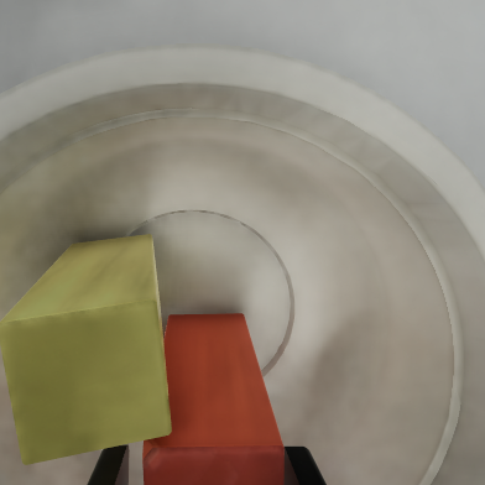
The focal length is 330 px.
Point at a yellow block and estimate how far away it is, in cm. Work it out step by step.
Pixel: (53, 344)
Edge pixels: (2, 360), (163, 340)
Size in the image = √((163 - 2)² + (360 - 340)²) = 162 px
True size ≈ 2.9 cm
Depth = focal length · true size / size in the image = 330 · 2.9 / 162 = 5.9 cm
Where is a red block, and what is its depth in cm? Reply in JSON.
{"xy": [230, 410], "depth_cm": 7.6}
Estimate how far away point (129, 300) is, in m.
0.064
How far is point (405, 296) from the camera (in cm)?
9.5
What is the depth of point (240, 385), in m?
0.085
